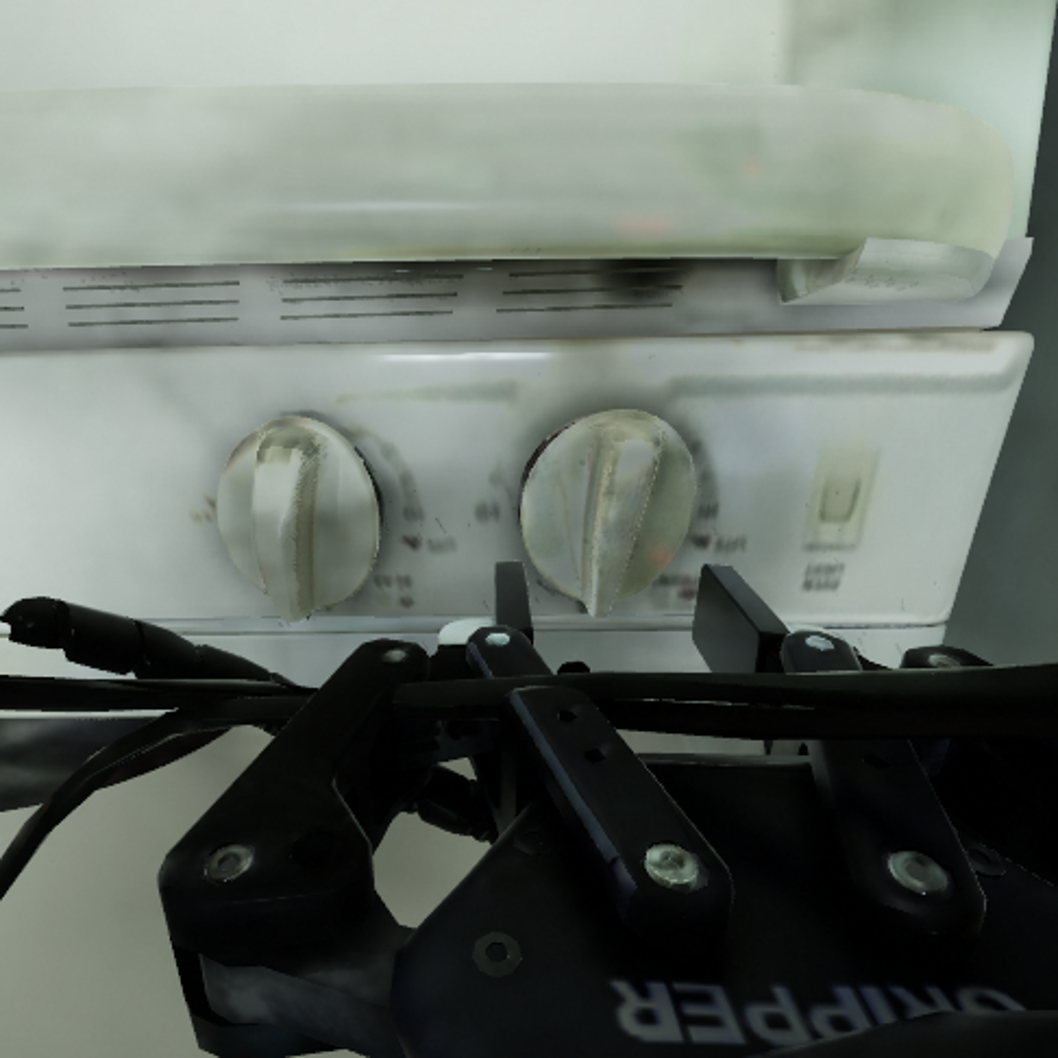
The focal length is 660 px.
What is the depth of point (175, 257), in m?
0.14
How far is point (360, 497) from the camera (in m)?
0.19
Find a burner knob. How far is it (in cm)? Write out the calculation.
Position in the image: (606, 477)
Edge pixels: (538, 572), (676, 433)
Size in pixels = sqrt((676 - 538)^2 + (572 - 433)^2) = 196 px
True size: about 5.5 cm
Distance = focal length * true size / size in pixels = 660 * 5.5 / 196 = 18.5 cm
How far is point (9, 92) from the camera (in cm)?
13.2
